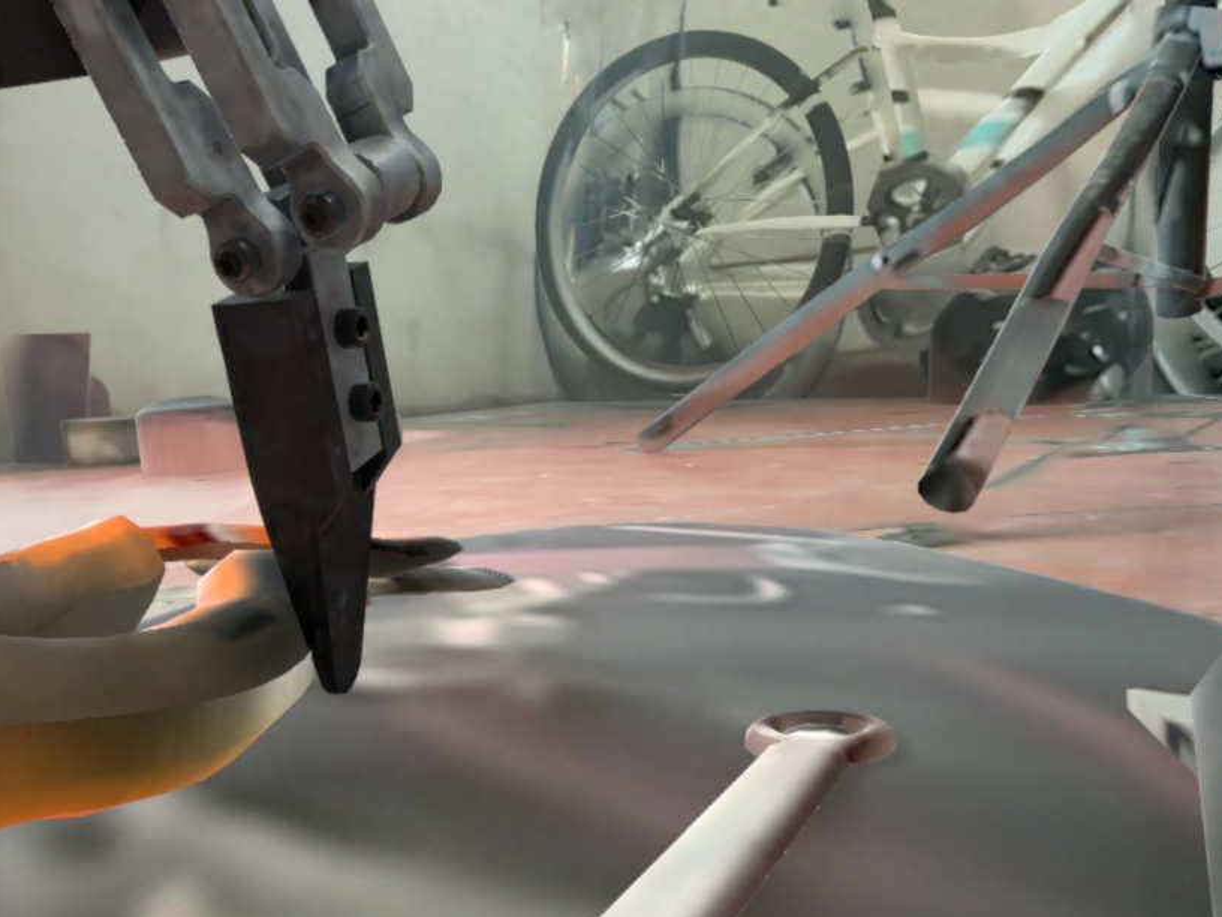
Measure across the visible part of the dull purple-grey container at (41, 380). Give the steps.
Actual size ≈ 15.1 cm
Endpoints: (41, 332), (41, 462)
Apparent size = 462 − 332 = 130 px
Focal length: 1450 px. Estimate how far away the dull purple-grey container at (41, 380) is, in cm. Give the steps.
Depth = focal length × actual size ÷ apparent size = 1450 × 15.1 ÷ 130 = 168.4 cm
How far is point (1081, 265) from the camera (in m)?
0.889
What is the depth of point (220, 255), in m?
0.173
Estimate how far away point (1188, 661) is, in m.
0.306
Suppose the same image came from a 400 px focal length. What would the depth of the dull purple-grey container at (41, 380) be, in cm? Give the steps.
Depth = focal length × actual size ÷ apparent size = 400 × 15.1 ÷ 130 = 46.5 cm
